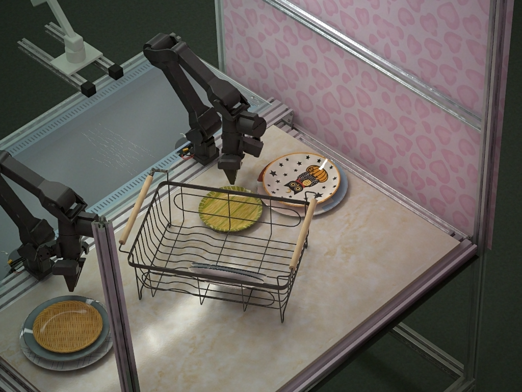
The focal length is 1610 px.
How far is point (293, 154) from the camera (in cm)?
456.5
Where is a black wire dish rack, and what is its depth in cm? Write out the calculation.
Pixel: (138, 203)
Edge pixels: (124, 229), (301, 258)
Apparent size = √((301 − 124)² + (258 − 229)²) = 179 px
Real size ≈ 47.0 cm
Depth = focal length × real size ÷ apparent size = 1610 × 47.0 ÷ 179 = 422.7 cm
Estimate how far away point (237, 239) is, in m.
4.376
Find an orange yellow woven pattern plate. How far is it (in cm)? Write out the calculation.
Pixel: (53, 322)
Edge pixels: (33, 326), (102, 326)
Apparent size = 102 − 33 = 69 px
Real size ≈ 17.8 cm
Depth = focal length × real size ÷ apparent size = 1610 × 17.8 ÷ 69 = 415.3 cm
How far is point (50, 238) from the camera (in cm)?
422.4
